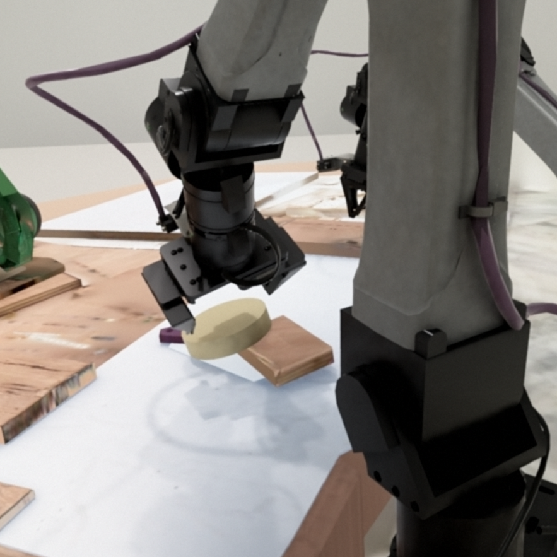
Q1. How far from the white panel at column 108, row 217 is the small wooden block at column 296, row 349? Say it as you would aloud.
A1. Thirty-five inches

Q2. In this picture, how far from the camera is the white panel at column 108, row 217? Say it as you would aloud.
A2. Fifty-five inches

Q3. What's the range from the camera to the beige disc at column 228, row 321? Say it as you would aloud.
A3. Twenty-seven inches

